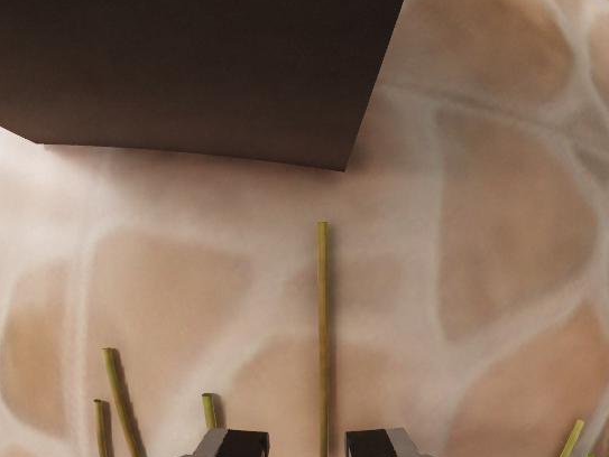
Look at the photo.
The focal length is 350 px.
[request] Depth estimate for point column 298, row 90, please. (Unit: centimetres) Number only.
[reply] 6.8
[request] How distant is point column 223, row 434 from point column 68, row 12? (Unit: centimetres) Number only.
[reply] 9.1
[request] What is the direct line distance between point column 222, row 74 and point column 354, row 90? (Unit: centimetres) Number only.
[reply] 2.6
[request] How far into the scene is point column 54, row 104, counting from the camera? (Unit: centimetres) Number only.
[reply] 8.3
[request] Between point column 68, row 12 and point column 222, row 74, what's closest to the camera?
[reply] point column 68, row 12
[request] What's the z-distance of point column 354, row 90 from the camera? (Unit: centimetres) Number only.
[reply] 6.4
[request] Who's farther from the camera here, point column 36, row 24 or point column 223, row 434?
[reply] point column 223, row 434
